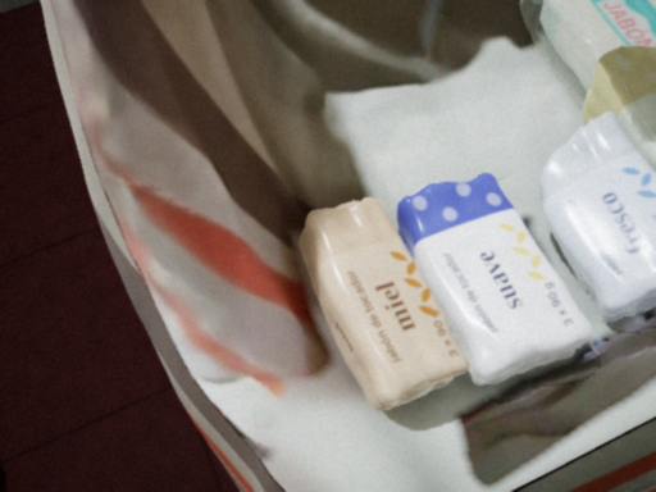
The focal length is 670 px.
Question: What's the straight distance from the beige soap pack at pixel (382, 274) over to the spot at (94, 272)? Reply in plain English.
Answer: The beige soap pack at pixel (382, 274) and the spot at (94, 272) sit about 807 millimeters from each other.

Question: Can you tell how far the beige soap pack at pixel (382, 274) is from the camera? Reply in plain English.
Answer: The estimated depth of the beige soap pack at pixel (382, 274) from the camera is 291 millimeters.

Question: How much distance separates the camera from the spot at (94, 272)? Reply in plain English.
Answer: The spot at (94, 272) is at a depth of 1005 millimeters.

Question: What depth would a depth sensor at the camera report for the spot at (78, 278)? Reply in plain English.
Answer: The spot at (78, 278) lies at roughly 1001 millimeters from the camera.

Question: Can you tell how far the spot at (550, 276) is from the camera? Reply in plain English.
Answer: From where the picture was taken, the spot at (550, 276) is about 300 millimeters away.

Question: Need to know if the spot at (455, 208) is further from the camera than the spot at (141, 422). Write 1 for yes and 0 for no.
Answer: 0

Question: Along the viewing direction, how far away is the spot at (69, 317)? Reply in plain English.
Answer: From the lens, the spot at (69, 317) is about 968 millimeters away.

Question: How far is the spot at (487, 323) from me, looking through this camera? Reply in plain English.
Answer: The spot at (487, 323) has a depth from the camera of 289 millimeters.

